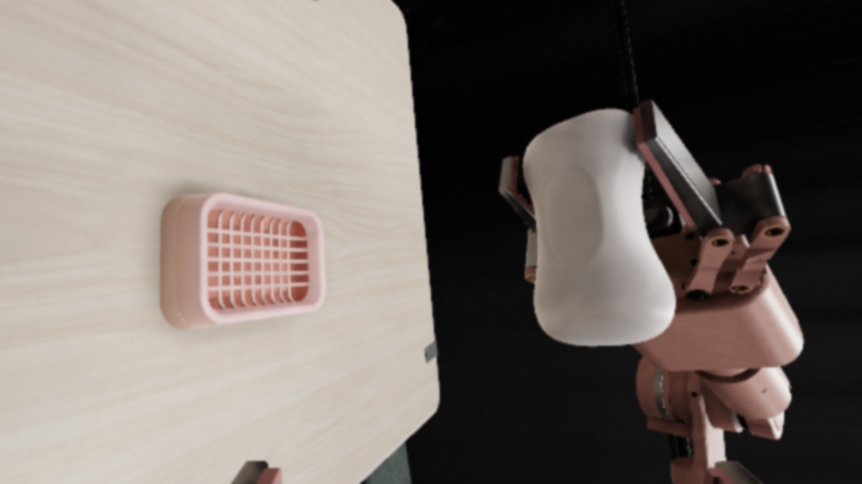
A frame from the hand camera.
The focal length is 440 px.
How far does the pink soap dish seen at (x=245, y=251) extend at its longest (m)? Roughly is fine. 0.12m.
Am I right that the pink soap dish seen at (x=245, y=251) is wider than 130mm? No.
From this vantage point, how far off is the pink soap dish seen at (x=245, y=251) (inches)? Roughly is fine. 13in.
